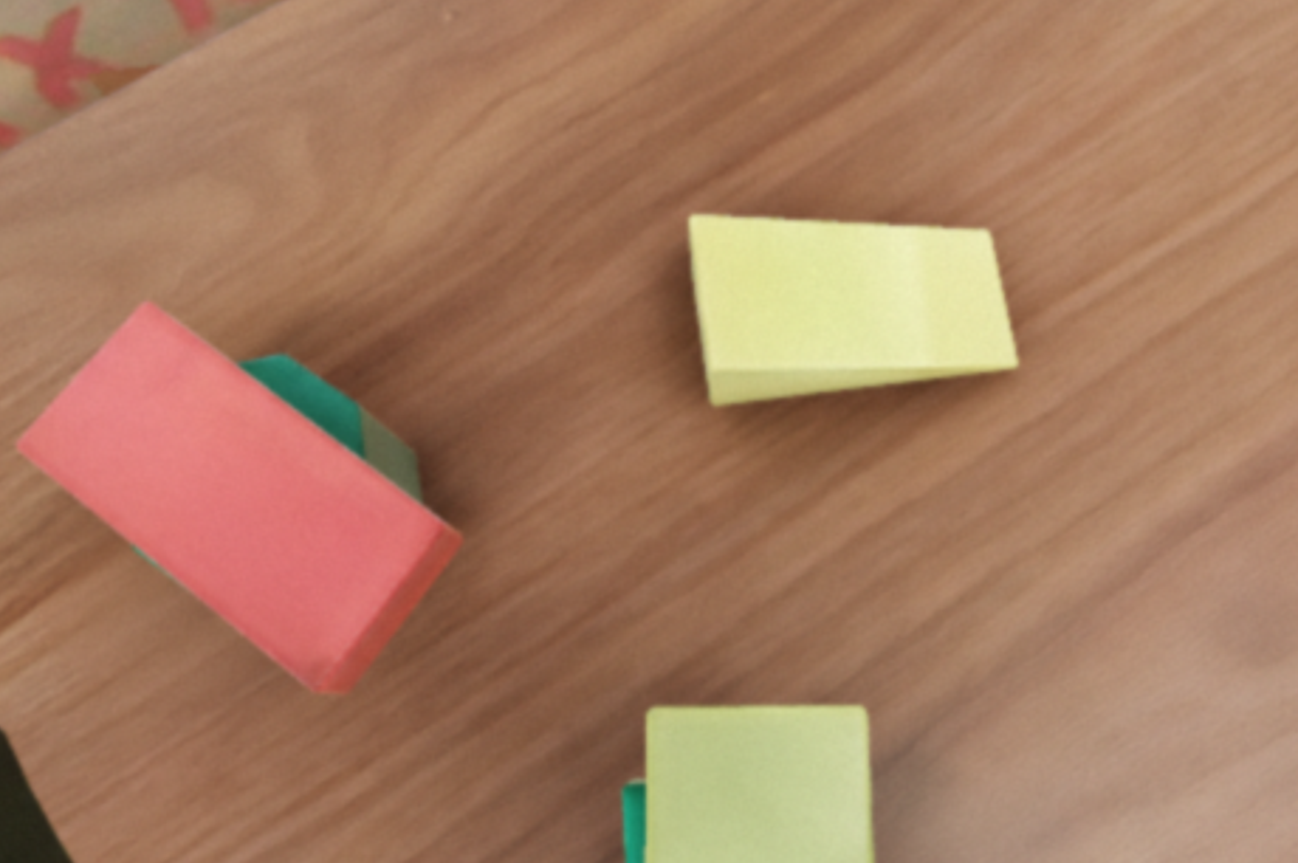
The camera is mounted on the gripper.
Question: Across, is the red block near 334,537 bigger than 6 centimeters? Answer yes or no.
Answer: no

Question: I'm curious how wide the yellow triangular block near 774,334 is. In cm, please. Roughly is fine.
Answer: 3 centimeters or so.

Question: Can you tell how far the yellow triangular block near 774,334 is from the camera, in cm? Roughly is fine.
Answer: It's about 22 centimeters away.

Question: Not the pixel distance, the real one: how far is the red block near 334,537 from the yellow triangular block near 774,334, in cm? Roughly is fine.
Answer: roughly 8 centimeters

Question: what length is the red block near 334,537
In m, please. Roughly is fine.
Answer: 0.06 meters or so.

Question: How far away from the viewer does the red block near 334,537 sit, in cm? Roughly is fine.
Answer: It's roughly 17 centimeters from the lens.

